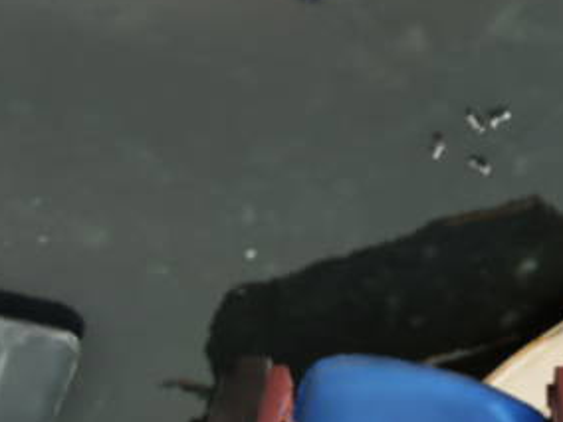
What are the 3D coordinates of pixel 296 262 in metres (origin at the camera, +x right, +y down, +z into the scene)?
(0.003, 0.010, 0.220)

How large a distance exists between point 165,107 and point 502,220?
0.226 ft

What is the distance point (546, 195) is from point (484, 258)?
19 millimetres

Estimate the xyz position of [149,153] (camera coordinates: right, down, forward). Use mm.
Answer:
(-23, -10, 203)

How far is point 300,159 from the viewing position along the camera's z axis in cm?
20.5

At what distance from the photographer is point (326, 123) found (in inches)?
7.87

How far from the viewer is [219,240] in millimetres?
216

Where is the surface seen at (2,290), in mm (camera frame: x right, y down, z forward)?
(-52, 15, 222)

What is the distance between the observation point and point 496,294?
22.8 centimetres

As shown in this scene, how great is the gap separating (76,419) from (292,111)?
0.295 feet

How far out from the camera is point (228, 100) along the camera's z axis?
0.644 feet

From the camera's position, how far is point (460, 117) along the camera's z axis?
0.200 metres

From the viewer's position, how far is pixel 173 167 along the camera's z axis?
205mm

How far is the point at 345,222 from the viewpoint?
21.5 cm

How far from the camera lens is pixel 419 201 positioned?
212 millimetres
